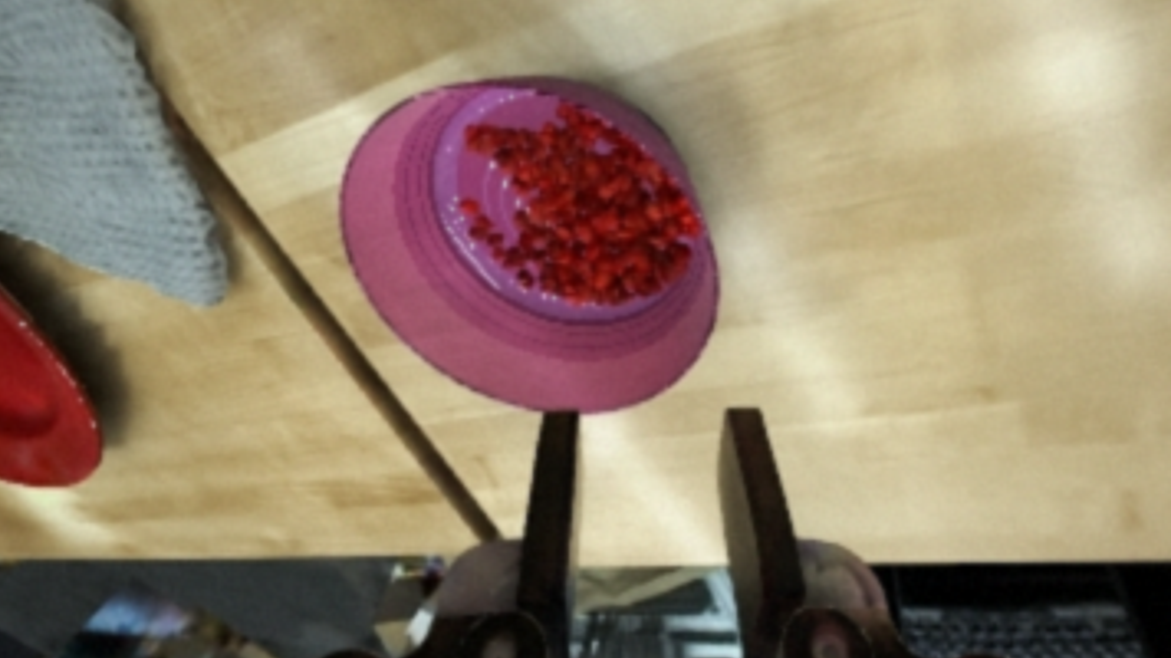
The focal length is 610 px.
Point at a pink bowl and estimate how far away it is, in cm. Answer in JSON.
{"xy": [583, 360], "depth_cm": 23.0}
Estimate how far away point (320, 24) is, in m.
0.205
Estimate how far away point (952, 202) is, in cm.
19.0
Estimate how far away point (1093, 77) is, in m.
0.163
